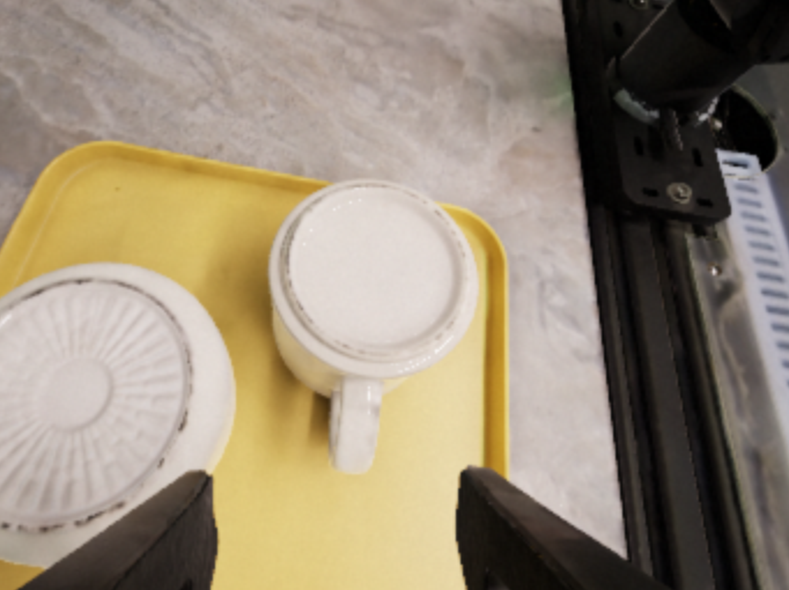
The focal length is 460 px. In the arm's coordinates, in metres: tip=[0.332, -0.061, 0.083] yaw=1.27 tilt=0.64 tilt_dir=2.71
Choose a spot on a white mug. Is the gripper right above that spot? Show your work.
White mug: at (401, 260)
Spot straight below the gripper: (300, 469)
Offset right in the image: about 0.036 m
Offset up in the image: about 0.077 m
Image right, in the arm's axes = (cos(yaw), sin(yaw)) = (cos(1.27), sin(1.27)) = (0.296, 0.955)
Image up, in the arm's axes = (-sin(yaw), cos(yaw)) = (-0.955, 0.296)
Move = offset right * image right + offset up * image up = 0.036 * (0.296, 0.955) + 0.077 * (-0.955, 0.296) = (-0.063, 0.057) m
Target = tip + move = (0.332, -0.061) + (-0.063, 0.057) = (0.269, -0.004) m
Distance to move = sqrt((-0.063)^2 + 0.057^2) = 0.085 m
Lined up (within 0.02 m)? 0.085 >= 0.02, so no
